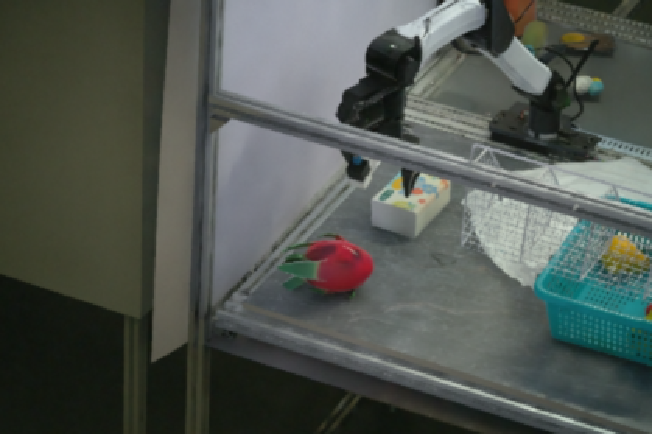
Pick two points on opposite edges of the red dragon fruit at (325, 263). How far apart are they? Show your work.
Physical span ≈ 15.4 cm
Opposite edges: (283, 258), (373, 269)
Span in the image = √((373 − 283)² + (269 − 258)²) = 91 px
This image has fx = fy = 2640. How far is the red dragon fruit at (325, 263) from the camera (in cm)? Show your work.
Depth = focal length × physical span ÷ span in the image = 2640 × 15.4 ÷ 91 = 446.8 cm
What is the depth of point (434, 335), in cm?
438.0
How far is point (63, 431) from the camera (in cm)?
535.4
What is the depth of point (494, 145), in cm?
492.3
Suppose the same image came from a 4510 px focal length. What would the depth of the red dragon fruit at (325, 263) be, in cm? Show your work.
Depth = focal length × physical span ÷ span in the image = 4510 × 15.4 ÷ 91 = 763.2 cm
